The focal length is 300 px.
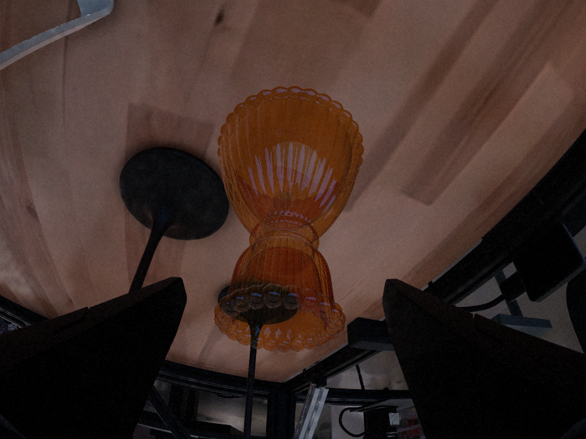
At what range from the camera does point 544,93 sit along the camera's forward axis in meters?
0.108

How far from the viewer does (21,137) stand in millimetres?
134

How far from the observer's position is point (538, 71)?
0.101 meters

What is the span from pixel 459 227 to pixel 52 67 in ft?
0.853

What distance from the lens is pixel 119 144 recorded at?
0.470 feet

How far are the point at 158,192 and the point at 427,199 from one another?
150mm

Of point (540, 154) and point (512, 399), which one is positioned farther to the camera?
point (540, 154)

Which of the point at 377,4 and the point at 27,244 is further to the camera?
the point at 27,244

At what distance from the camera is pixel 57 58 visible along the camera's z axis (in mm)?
104

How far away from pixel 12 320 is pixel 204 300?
1.428 ft

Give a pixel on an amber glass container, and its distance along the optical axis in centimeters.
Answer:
[270,160], 10.5 centimeters

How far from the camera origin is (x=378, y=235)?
188mm

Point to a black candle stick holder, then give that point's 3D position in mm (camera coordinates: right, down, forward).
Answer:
[158,177], at (-70, -22, 146)

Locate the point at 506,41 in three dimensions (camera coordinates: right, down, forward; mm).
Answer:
(95, -81, 95)

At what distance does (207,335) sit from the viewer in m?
0.315

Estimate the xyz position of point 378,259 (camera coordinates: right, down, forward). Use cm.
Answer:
(6.0, 2.8, 20.6)

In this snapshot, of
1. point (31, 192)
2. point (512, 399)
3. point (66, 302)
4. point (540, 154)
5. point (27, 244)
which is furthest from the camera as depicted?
point (66, 302)

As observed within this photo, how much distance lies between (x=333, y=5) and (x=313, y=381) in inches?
16.30

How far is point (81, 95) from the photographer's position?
0.395ft
